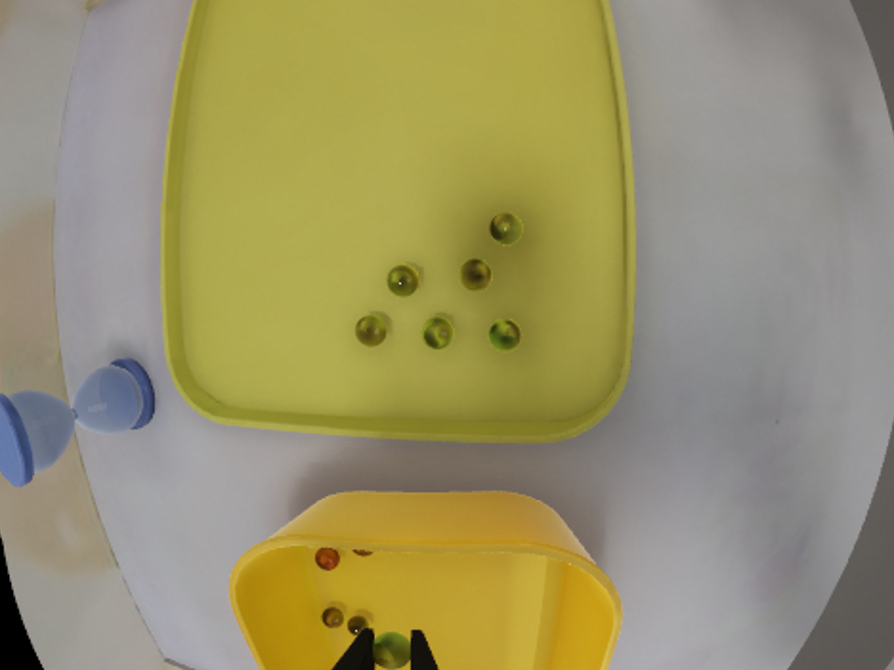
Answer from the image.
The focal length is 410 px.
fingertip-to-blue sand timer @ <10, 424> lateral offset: left 154 mm
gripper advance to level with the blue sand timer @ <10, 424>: 6 mm
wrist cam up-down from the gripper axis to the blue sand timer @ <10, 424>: up 61 mm
